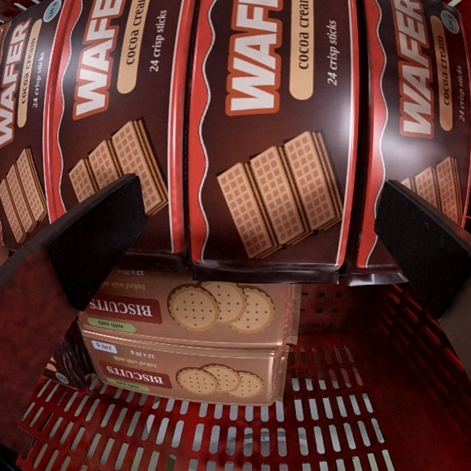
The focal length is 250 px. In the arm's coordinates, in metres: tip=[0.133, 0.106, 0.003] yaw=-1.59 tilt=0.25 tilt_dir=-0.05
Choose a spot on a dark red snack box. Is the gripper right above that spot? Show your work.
Dark red snack box: pixel (276, 181)
Going straight down, the gripper lands at: (260, 193)
Gap right in the image ≈ 0.008 m
Gap up in the image ≈ 0.006 m
Image right, in the arm's axes = (cos(yaw), sin(yaw)) = (cos(-1.59), sin(-1.59)) = (-0.019, -1.000)
Image up, in the arm's axes = (-sin(yaw), cos(yaw)) = (1.000, -0.019)
Move = gap right · image right + gap up · image up = 0.008 · (-0.019, -1.000) + 0.006 · (1.000, -0.019) = (0.006, -0.008) m
New position = tip + move = (0.133, 0.106) + (0.006, -0.008) = (0.139, 0.098) m
Length of the move = √(0.006² + (-0.008)²) = 0.010 m
Lined up (within 0.02 m)? 0.010 < 0.02, so yes
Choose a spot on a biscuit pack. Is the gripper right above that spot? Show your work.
Biscuit pack: pixel (237, 387)
Going straight down, the gripper lands at: (260, 193)
Gap right in the image ≈ -0.018 m
Gap up in the image ≈ -0.178 m
Image right, in the arm's axes = (cos(yaw), sin(yaw)) = (cos(-1.59), sin(-1.59)) = (-0.019, -1.000)
Image up, in the arm's axes = (-sin(yaw), cos(yaw)) = (1.000, -0.019)
Move = gap right · image right + gap up · image up = -0.018 · (-0.019, -1.000) + (-0.178) · (1.000, -0.019) = (-0.178, 0.021) m
New position = tip + move = (0.133, 0.106) + (-0.178, 0.021) = (-0.045, 0.127) m
Length of the move = √((-0.178)² + 0.021²) = 0.179 m
Lined up (within 0.02 m)? 0.179 ≥ 0.02, so no
